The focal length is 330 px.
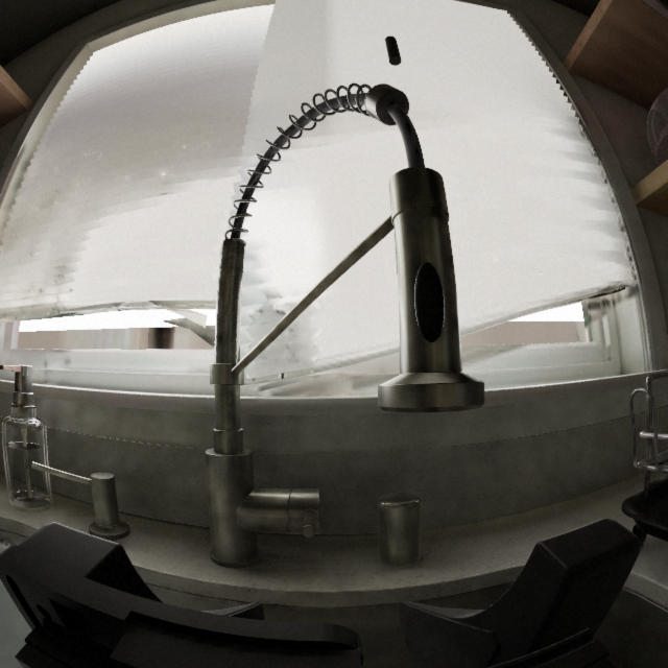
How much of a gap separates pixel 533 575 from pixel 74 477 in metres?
0.404

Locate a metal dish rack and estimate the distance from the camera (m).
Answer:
(646, 462), 0.179 m

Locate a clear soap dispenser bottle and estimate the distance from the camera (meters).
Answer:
(38, 496), 0.270 meters

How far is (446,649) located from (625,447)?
522 mm

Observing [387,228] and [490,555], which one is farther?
[490,555]

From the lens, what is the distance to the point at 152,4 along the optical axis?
58.2 centimetres

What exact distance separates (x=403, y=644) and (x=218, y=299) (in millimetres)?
379

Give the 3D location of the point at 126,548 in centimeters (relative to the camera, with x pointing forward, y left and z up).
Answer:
(24.9, 21.7, -22.4)

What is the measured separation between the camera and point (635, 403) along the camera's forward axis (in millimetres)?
369

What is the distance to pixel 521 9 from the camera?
0.573 m

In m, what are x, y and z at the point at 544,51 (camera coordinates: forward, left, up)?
(0.513, -0.546, 0.733)

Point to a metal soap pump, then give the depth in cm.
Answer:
(103,487), 27.6 cm

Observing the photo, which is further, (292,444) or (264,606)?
(292,444)

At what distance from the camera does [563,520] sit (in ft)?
0.943

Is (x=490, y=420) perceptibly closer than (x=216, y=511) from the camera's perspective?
No

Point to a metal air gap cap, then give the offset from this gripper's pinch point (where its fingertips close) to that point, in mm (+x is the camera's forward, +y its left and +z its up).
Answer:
(398, 529), offset (153, -60, -55)

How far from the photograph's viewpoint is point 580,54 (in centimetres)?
44.0

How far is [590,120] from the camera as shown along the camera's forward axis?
0.467 meters

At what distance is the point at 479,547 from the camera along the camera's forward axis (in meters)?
0.274

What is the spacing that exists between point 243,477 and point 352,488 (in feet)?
0.451

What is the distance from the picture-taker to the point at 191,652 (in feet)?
0.076

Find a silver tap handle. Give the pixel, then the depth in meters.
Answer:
(300,518), 0.269 meters
